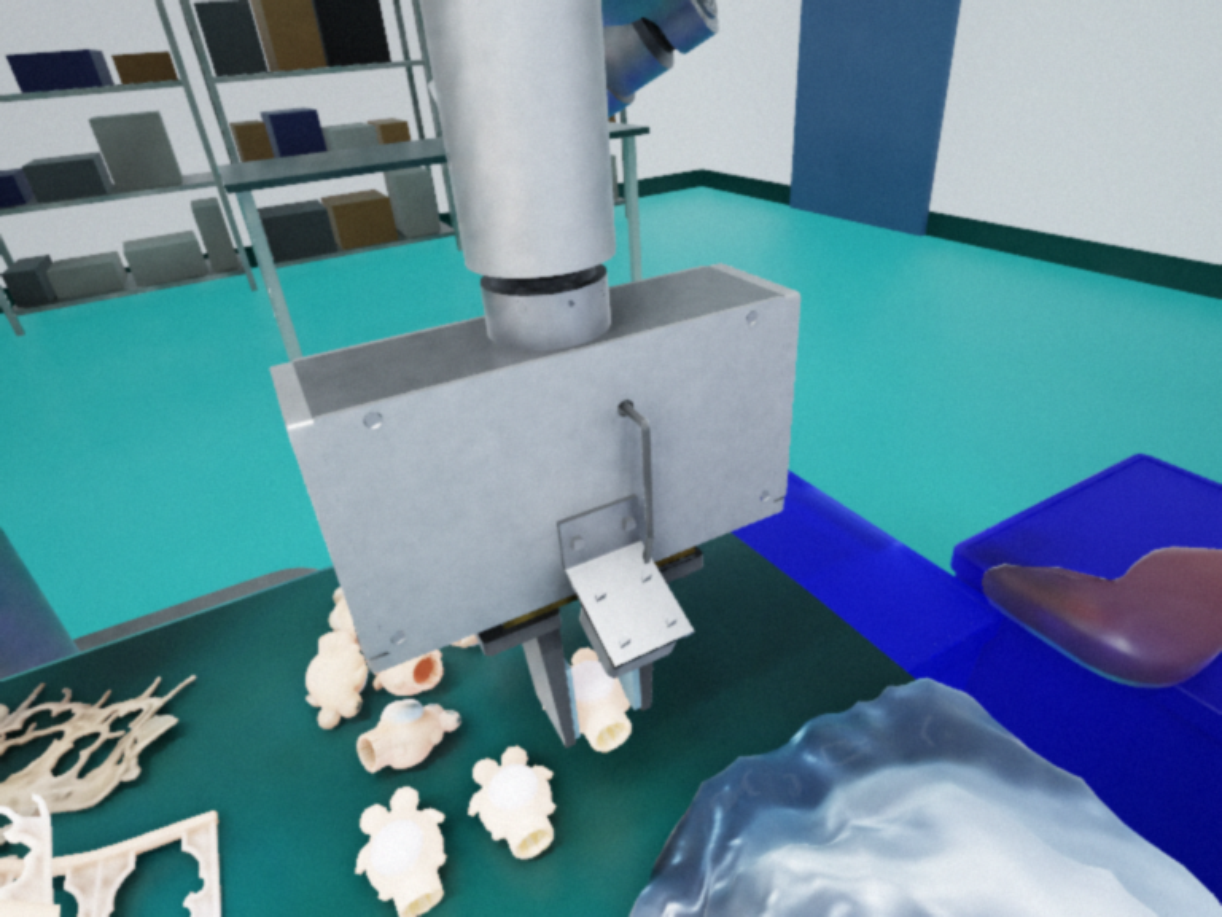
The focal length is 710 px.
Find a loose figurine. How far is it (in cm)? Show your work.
Pixel: (347, 672)
Edge pixels: (325, 729), (345, 632)
Apparent size = sqrt((345 - 325)^2 + (729 - 632)^2) = 99 px
True size: about 4.7 cm
Distance = focal length * true size / apparent size = 710 * 4.7 / 99 = 33.7 cm
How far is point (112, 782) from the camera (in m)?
0.33
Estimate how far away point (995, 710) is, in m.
0.91
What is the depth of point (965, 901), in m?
0.19
